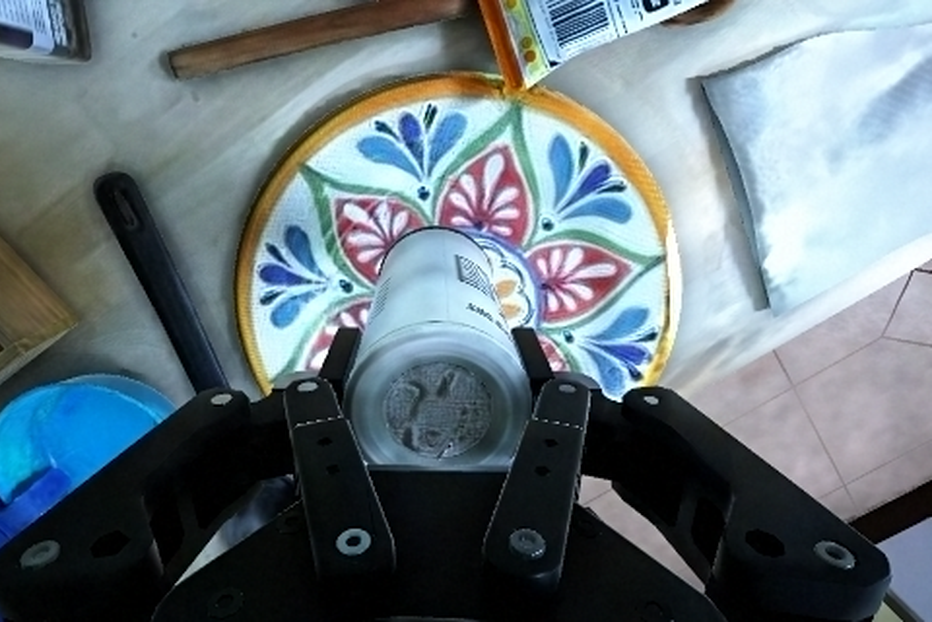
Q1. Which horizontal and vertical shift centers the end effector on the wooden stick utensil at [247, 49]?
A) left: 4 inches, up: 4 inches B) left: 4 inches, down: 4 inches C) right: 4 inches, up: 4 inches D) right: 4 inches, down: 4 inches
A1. A

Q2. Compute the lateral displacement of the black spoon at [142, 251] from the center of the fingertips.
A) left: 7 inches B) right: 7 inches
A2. A

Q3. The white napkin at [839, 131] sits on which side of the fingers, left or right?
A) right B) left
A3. A

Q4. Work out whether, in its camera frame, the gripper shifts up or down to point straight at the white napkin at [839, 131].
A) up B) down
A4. A

